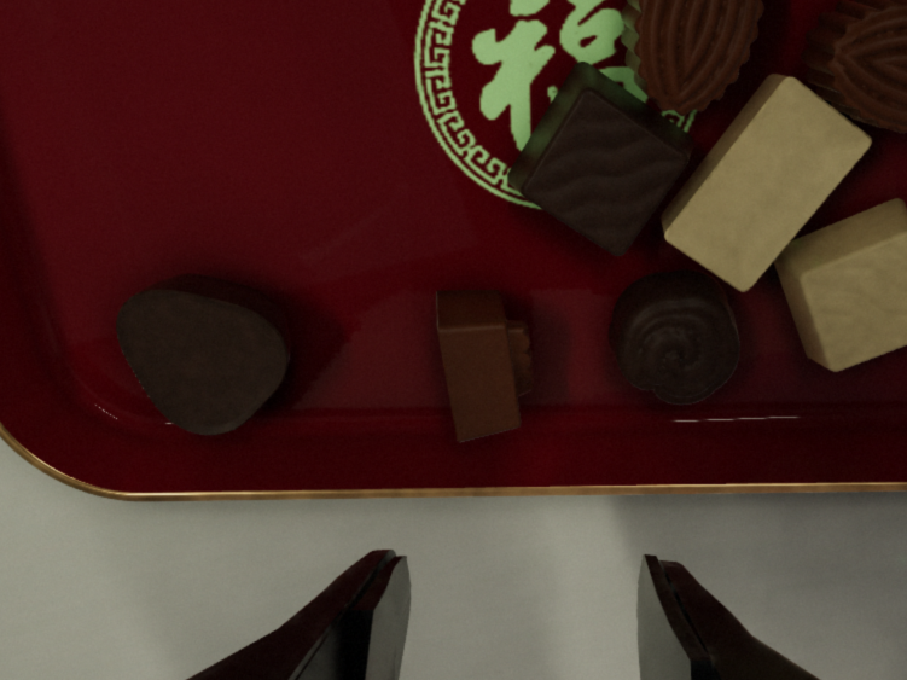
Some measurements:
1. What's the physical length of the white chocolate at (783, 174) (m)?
0.036
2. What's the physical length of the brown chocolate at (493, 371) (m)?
0.031
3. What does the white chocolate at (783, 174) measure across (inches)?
0.9
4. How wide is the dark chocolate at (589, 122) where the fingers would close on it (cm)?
2.8
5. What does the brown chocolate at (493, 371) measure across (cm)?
1.9
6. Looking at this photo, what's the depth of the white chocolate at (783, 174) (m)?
0.175
